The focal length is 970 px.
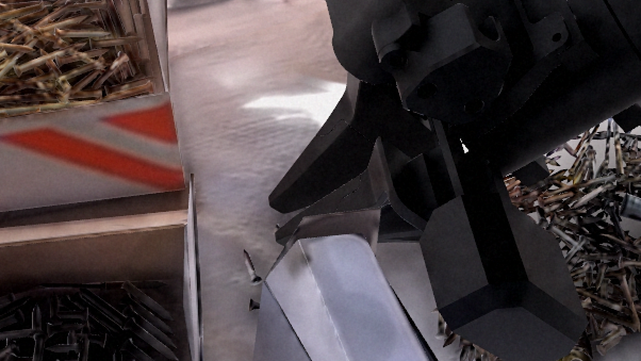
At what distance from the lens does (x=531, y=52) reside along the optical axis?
12.25 inches

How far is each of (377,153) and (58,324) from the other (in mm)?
126

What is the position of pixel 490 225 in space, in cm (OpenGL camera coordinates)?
(5.3, -1.4, -30.1)

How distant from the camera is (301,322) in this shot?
0.276 m

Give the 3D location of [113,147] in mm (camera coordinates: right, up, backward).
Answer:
(-84, 13, -396)

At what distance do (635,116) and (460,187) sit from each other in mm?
70

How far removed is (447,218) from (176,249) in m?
0.103

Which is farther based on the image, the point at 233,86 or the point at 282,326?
the point at 233,86

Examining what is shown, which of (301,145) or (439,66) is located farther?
(301,145)

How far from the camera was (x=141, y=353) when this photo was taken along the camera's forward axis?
34.0 centimetres

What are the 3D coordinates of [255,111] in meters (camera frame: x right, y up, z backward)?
(-0.030, 0.032, -0.453)

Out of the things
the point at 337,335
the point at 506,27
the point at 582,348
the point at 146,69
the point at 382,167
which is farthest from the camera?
the point at 146,69

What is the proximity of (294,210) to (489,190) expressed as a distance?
0.327 feet

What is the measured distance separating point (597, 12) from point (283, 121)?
0.178m

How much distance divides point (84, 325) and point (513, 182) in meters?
0.192

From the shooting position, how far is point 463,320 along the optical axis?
293mm

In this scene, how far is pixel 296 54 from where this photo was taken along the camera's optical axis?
0.477 meters

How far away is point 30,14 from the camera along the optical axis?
1.327ft

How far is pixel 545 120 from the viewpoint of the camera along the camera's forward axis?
0.328 meters

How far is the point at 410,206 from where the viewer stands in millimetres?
330

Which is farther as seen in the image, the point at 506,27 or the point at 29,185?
the point at 29,185

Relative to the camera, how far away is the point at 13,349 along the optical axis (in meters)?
0.334

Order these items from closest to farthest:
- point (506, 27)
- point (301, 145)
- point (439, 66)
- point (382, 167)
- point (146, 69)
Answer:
point (439, 66) → point (506, 27) → point (382, 167) → point (146, 69) → point (301, 145)
